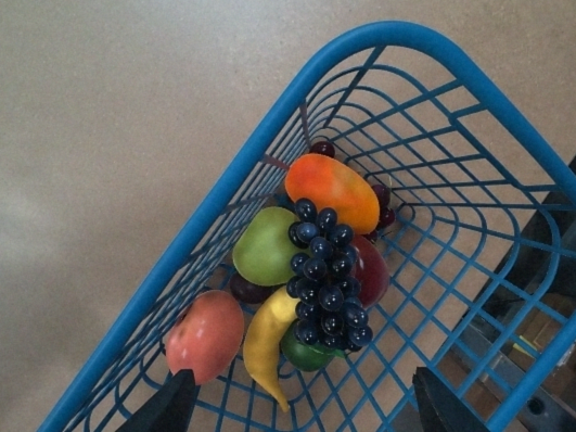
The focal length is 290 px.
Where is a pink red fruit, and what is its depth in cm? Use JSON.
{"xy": [208, 351], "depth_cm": 23.7}
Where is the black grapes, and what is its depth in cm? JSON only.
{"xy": [330, 316], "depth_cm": 21.6}
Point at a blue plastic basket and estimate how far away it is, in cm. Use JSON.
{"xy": [231, 181], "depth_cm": 12.5}
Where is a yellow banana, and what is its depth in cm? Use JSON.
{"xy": [265, 361], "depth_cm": 29.7}
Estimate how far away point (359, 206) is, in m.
0.271
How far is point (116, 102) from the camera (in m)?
0.260
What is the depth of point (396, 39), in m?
0.130
